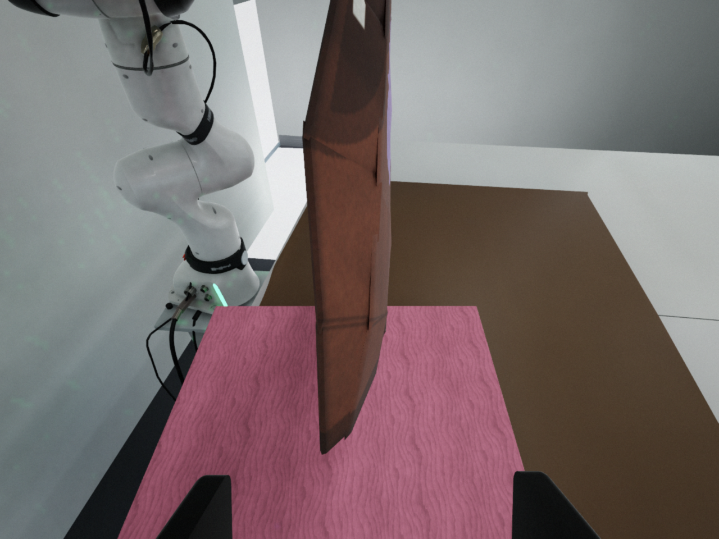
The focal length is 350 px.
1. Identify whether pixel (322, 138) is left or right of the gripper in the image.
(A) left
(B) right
(A) left
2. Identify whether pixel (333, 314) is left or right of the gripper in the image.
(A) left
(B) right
(A) left
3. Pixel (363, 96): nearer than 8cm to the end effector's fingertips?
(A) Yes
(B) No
(B) No
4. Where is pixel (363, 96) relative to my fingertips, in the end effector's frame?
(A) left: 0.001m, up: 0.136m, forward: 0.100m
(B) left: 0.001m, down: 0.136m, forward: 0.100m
(A) left: 0.001m, up: 0.136m, forward: 0.100m
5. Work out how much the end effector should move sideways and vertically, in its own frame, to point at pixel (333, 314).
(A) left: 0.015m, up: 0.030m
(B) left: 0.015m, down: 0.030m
(A) left: 0.015m, up: 0.030m
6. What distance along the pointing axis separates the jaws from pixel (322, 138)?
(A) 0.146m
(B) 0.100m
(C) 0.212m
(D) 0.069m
(D) 0.069m
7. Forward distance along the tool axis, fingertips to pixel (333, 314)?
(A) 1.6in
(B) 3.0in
(B) 3.0in
